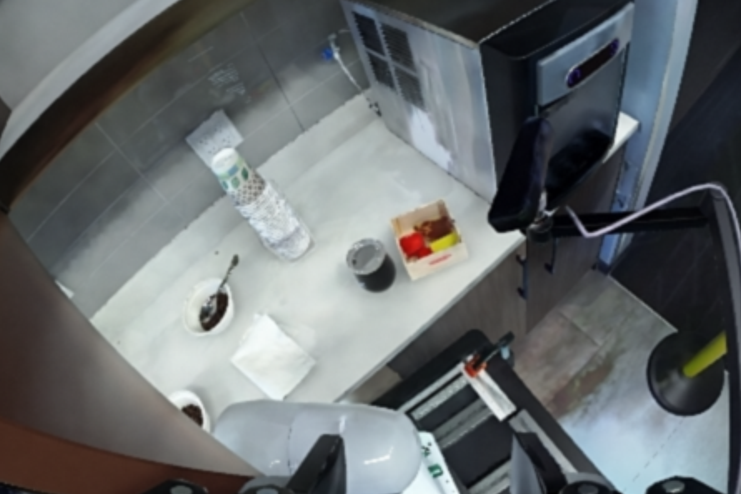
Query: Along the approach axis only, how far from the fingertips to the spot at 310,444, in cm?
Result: about 26.7 cm
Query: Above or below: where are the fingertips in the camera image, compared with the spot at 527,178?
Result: below
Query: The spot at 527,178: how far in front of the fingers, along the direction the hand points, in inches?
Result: about 12.1 in
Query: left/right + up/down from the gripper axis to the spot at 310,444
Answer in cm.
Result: left: 11.8 cm, then down: 12.8 cm
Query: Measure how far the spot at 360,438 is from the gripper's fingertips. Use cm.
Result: about 29.7 cm
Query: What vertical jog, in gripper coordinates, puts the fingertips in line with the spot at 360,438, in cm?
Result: down: 11.5 cm
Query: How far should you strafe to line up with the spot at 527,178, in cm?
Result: right: 10.6 cm
